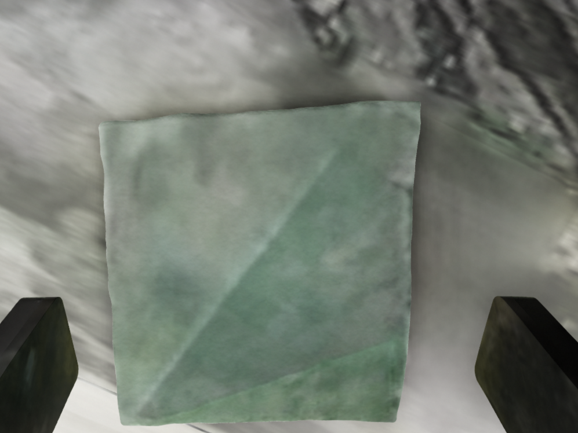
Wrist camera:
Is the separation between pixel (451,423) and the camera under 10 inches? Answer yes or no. yes
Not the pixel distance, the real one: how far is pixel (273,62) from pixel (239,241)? 1.8 inches
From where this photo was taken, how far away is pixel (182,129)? 3.4 inches
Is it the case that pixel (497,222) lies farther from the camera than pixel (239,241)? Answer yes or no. yes
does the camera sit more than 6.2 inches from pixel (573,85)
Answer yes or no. no
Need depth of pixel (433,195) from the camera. 4.5 inches
